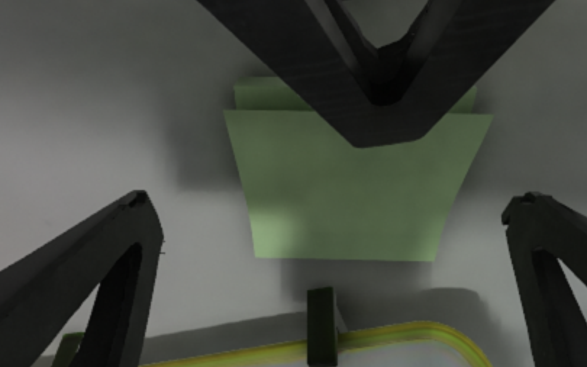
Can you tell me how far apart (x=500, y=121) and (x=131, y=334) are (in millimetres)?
128

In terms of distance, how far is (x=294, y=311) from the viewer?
0.19m

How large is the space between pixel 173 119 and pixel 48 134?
0.163ft

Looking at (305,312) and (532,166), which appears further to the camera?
(305,312)

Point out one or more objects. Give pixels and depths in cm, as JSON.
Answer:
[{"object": "black whiteboard stand", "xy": [331, 319], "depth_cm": 16.8}]

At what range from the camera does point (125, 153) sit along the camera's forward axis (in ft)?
0.47

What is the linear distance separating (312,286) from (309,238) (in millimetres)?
42

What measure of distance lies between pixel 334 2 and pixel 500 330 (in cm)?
20.8

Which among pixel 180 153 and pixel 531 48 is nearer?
pixel 531 48

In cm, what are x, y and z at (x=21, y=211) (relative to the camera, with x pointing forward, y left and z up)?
(16.5, 11.8, -1.2)

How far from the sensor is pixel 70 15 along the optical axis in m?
0.12

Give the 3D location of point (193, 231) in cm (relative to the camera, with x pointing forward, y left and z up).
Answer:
(16.4, 4.4, -2.1)

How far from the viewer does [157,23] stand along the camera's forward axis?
0.11 m

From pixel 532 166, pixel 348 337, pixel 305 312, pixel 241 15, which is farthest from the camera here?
pixel 305 312

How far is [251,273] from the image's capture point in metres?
0.18

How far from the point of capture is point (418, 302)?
18.1cm

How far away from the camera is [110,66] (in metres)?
0.12

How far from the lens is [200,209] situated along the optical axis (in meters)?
0.16
